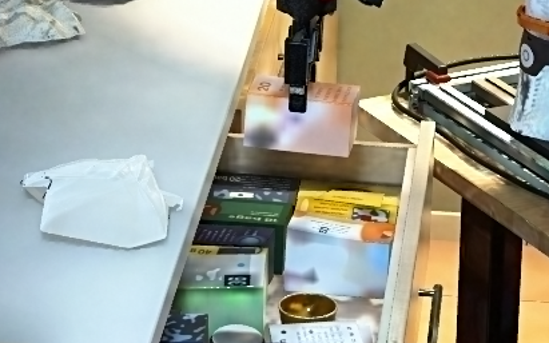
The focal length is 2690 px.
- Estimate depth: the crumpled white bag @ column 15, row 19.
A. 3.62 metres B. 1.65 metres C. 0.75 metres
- A
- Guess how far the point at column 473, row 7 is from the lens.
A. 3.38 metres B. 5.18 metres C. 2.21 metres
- B
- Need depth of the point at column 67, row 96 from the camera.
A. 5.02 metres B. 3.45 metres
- B
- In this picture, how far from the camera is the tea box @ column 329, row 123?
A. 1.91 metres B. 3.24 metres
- B
